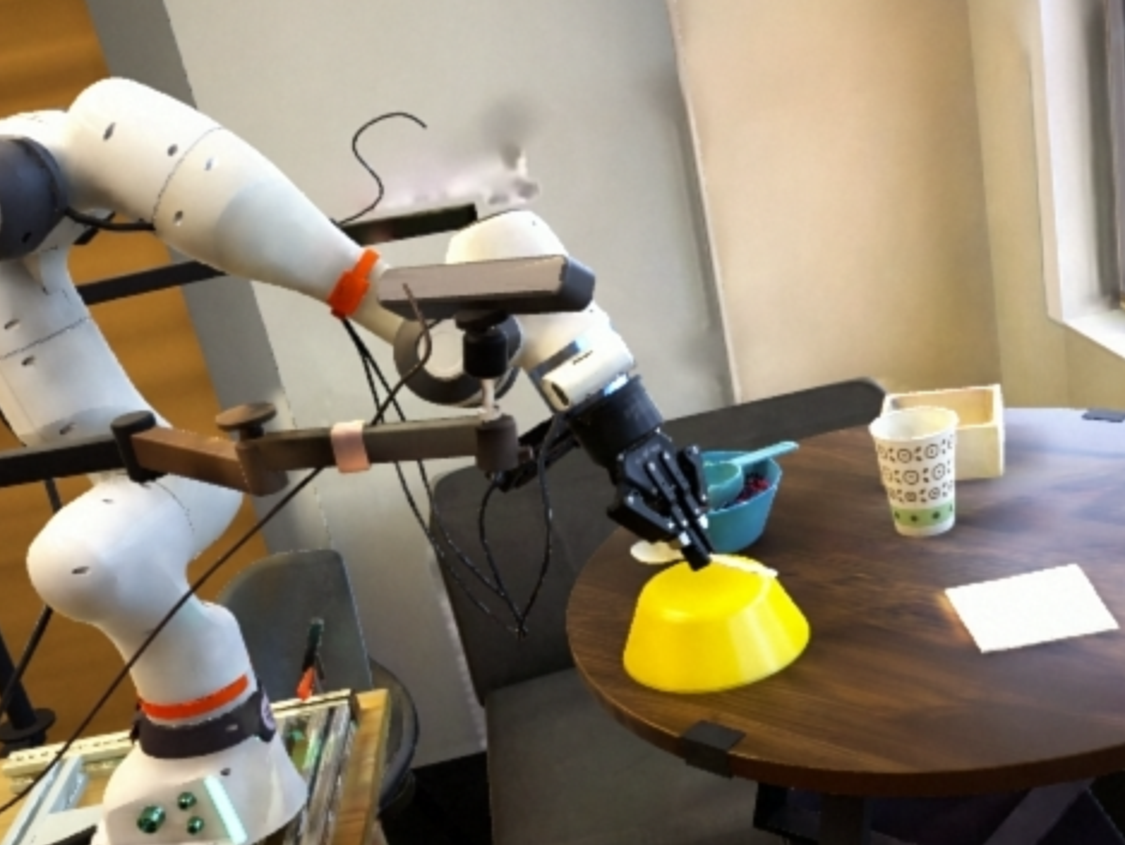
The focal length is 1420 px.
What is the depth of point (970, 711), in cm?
113.8
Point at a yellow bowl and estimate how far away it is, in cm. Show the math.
Pixel: (670, 634)
Opposite edges: (630, 627), (807, 627)
Apparent size = 807 − 630 = 177 px
True size ≈ 16.1 cm
Depth = focal length × true size ÷ apparent size = 1420 × 16.1 ÷ 177 = 129.2 cm
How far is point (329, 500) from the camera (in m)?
3.00
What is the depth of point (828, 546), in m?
1.46
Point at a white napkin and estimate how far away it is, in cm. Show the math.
Pixel: (1025, 606)
Opposite edges: (964, 622), (1098, 596)
Apparent size = √((1098 − 964)² + (622 − 596)²) = 136 px
True size ≈ 12.2 cm
Depth = focal length × true size ÷ apparent size = 1420 × 12.2 ÷ 136 = 127.4 cm
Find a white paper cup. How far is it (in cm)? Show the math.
Pixel: (924, 476)
Opposite edges: (913, 408), (913, 537)
Apparent size = 537 − 408 = 129 px
True size ≈ 13.4 cm
Depth = focal length × true size ÷ apparent size = 1420 × 13.4 ÷ 129 = 147.5 cm
